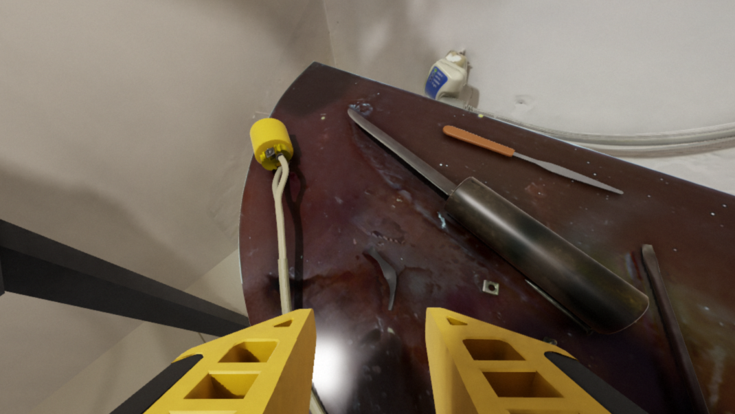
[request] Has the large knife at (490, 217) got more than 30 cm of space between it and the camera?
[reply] No
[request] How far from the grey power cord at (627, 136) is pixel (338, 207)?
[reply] 35.7 cm
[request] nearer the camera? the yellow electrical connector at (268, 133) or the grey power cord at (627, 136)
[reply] The yellow electrical connector
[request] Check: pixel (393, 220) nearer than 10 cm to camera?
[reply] No
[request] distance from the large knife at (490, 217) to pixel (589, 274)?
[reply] 5.4 cm
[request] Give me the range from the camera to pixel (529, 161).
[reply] 22.3 cm
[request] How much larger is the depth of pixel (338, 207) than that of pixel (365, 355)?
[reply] 5.2 cm
